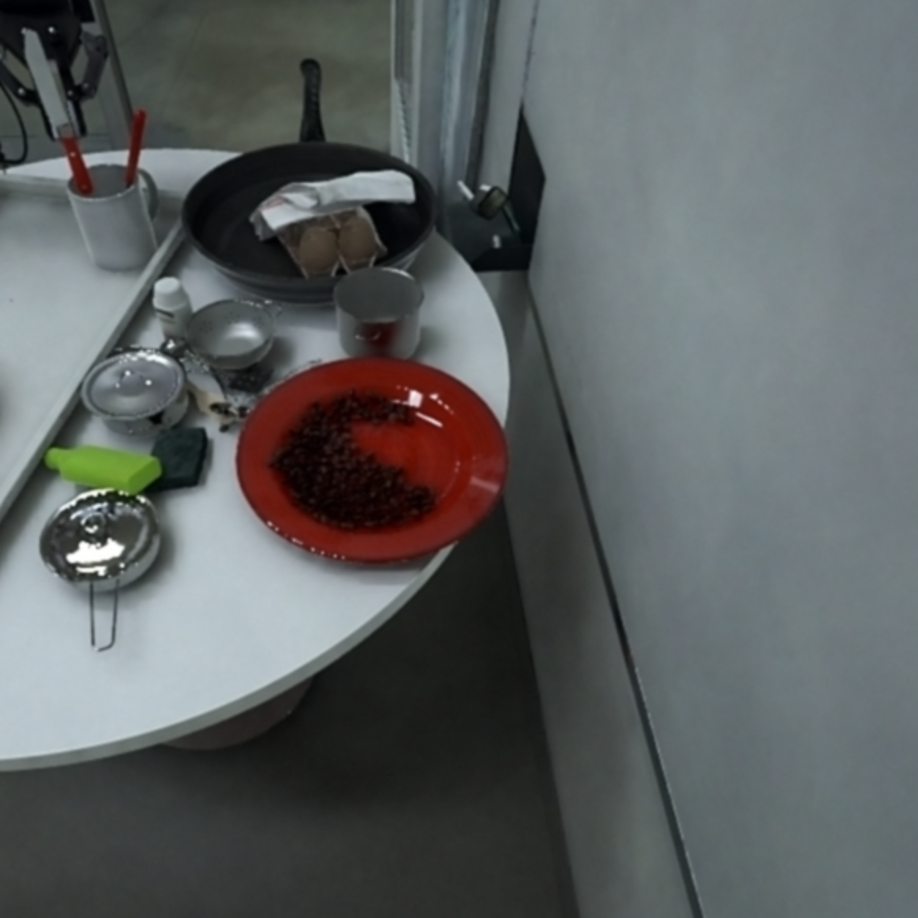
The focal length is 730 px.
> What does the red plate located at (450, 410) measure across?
25.8 centimetres
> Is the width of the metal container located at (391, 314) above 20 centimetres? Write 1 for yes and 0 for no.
0
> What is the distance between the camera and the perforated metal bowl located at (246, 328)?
81.8 centimetres
